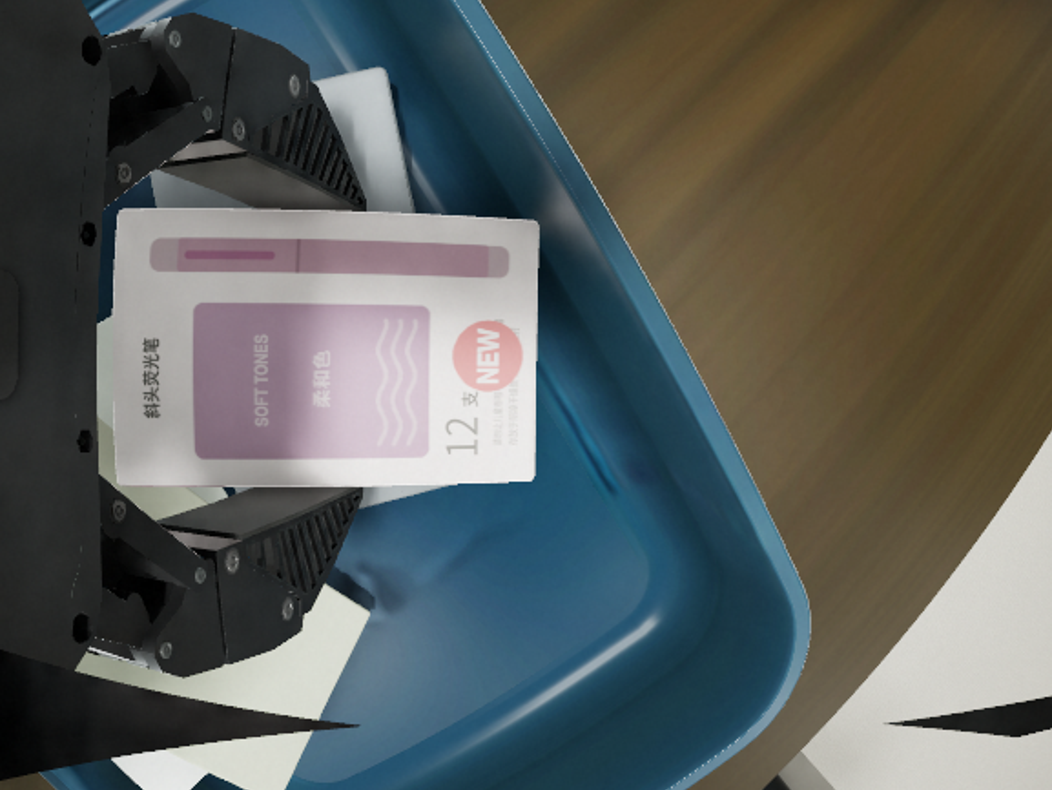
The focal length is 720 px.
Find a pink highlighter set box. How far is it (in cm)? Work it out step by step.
Pixel: (310, 365)
Endpoints: (326, 209), (326, 486)
Size in the image = 486 - 209 = 277 px
Real size: about 7.5 cm
Depth = focal length * real size / size in the image = 720 * 7.5 / 277 = 19.5 cm
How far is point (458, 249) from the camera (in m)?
0.194
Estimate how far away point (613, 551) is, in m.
0.268
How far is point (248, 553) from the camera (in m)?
0.135
